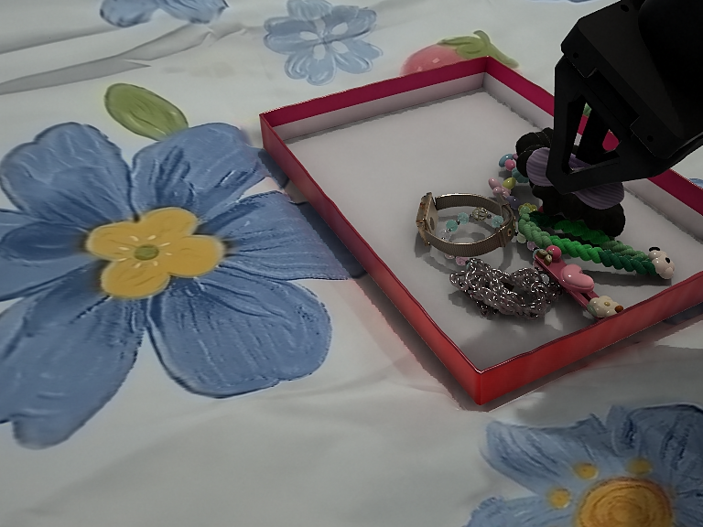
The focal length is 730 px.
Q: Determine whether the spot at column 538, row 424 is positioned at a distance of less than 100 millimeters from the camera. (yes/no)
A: no
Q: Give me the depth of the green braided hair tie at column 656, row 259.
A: 439 millimeters
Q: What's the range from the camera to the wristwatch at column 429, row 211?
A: 469 millimeters
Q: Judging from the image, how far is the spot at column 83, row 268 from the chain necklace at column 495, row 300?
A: 246 millimeters
